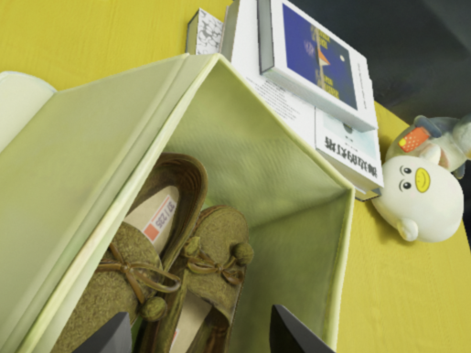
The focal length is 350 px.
What's the camera's distance to the book at pixel (336, 83), in inches? A rough figure will do.
Answer: 21 inches.
What's the camera's distance to the grey patterned book at pixel (209, 37), in inches? A rough figure will do.
Answer: 20 inches.
What's the camera's distance to the white plush duck, in inches? A rough figure will do.
Answer: 24 inches.
For the white plush duck, is its width over 3.1 inches?
Answer: Yes.
